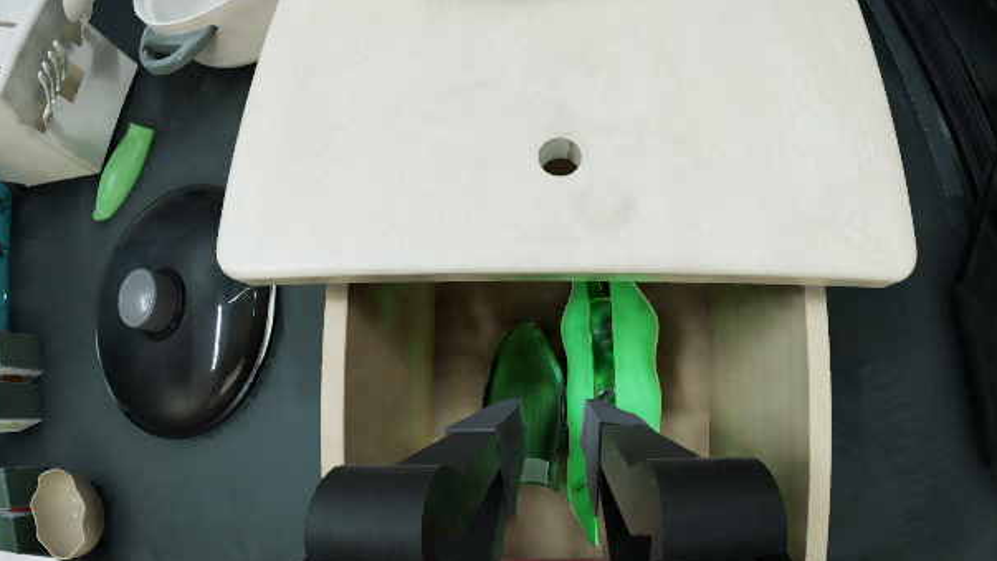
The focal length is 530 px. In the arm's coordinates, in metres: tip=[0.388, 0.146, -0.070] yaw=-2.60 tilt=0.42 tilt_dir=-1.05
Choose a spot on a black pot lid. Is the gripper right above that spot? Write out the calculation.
Black pot lid: at (161, 345)
Going straight down, the gripper lands at: (554, 413)
Error right in the image ≈ -0.175 m
Error up in the image ≈ 0.021 m
Image right, in the arm's axes = (cos(yaw), sin(yaw)) = (cos(-2.60), sin(-2.60)) = (-0.857, -0.516)
Image up, in the arm's axes = (-sin(yaw), cos(yaw)) = (0.516, -0.857)
Move = error right * image right + error up * image up = -0.175 * (-0.857, -0.516) + 0.021 * (0.516, -0.857) = (0.161, 0.072) m
New position = tip + move = (0.388, 0.146) + (0.161, 0.072) = (0.549, 0.218) m
Length of the move = sqrt(0.161^2 + 0.072^2) = 0.176 m
Lined up (within 0.02 m)? 0.176 >= 0.02, so no
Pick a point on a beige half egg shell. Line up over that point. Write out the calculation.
Beige half egg shell: at (75, 532)
Going straight down, the gripper lands at: (554, 413)
Error right in the image ≈ -0.254 m
Error up in the image ≈ -0.078 m
Image right, in the arm's axes = (cos(yaw), sin(yaw)) = (cos(-2.60), sin(-2.60)) = (-0.857, -0.516)
Image up, in the arm's axes = (-sin(yaw), cos(yaw)) = (0.516, -0.857)
Move = error right * image right + error up * image up = -0.254 * (-0.857, -0.516) + (-0.078) * (0.516, -0.857) = (0.177, 0.198) m
New position = tip + move = (0.388, 0.146) + (0.177, 0.198) = (0.565, 0.344) m
Length of the move = sqrt(0.177^2 + 0.198^2) = 0.266 m
Lined up before the move (within 0.02 m)? 0.266 >= 0.02, so no
